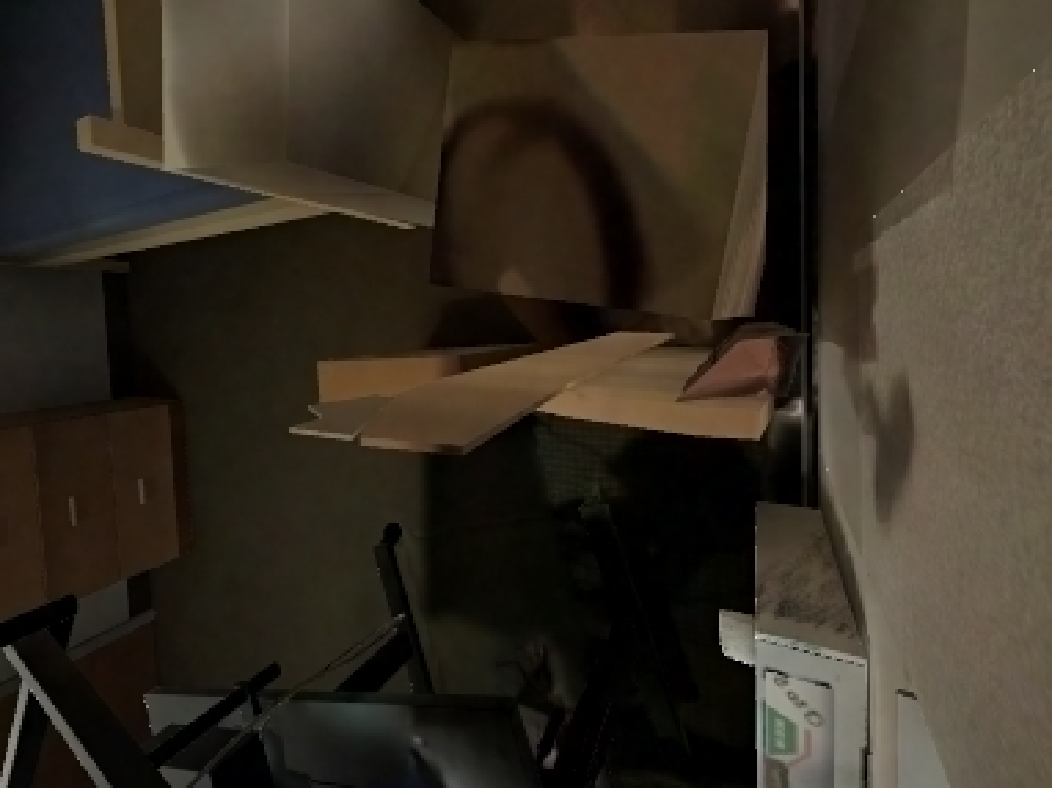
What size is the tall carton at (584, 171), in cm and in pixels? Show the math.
True size ≈ 21.7 cm
Opposite edges: (441, 168), (765, 175)
Size in the image = √((765 − 441)² + (175 − 168)²) = 324 px
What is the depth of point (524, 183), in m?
0.25
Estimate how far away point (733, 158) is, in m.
0.22
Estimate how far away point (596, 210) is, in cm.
24.0
